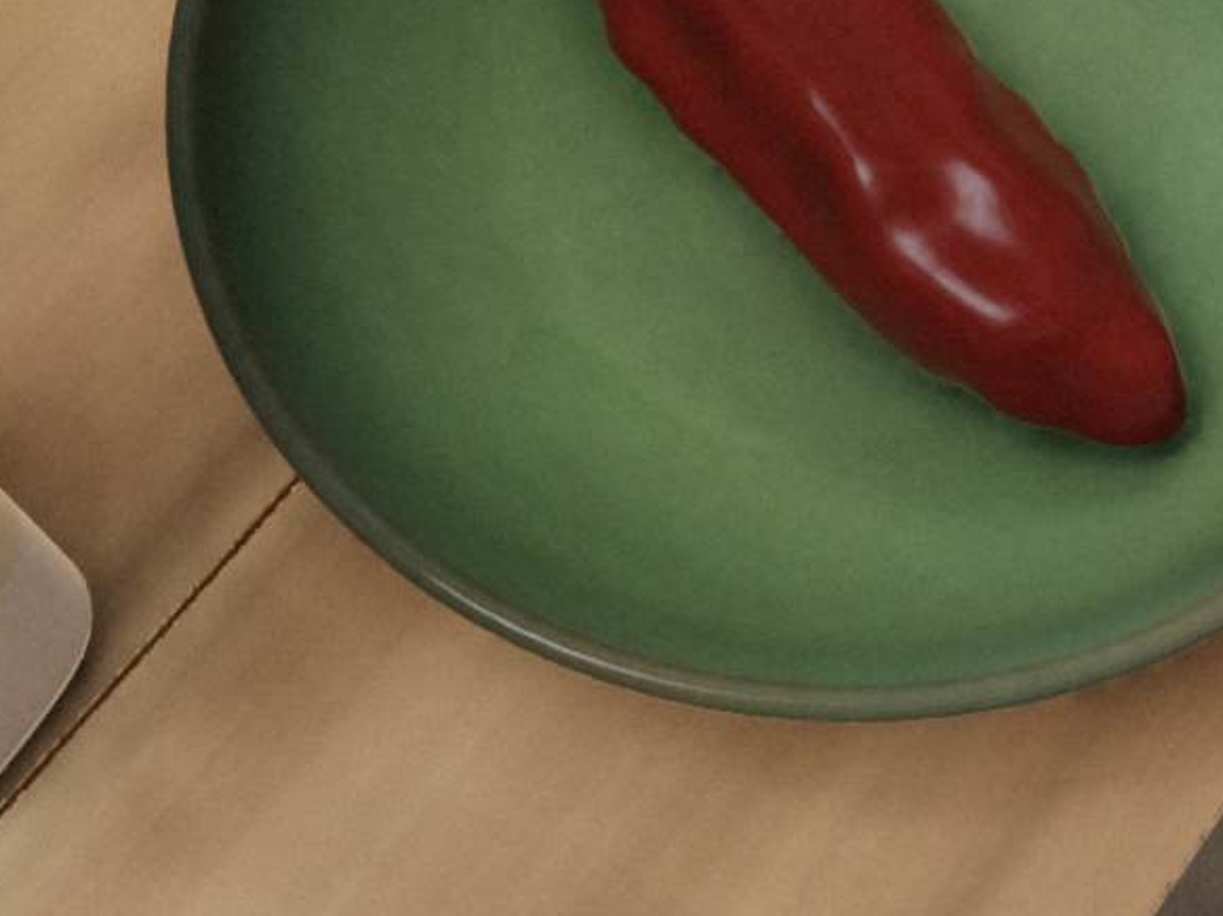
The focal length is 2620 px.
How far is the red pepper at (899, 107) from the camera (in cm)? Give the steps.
Actual size ≈ 4.2 cm
Opposite edges: (768, 221), (972, 44)
Size in the image = sqrt((972 - 768)^2 + (221 - 44)^2) = 270 px
Depth = focal length * actual size / size in the image = 2620 * 4.2 / 270 = 40.8 cm
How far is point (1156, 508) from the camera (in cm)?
39.4
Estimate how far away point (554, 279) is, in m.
0.42
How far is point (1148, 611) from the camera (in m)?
0.36
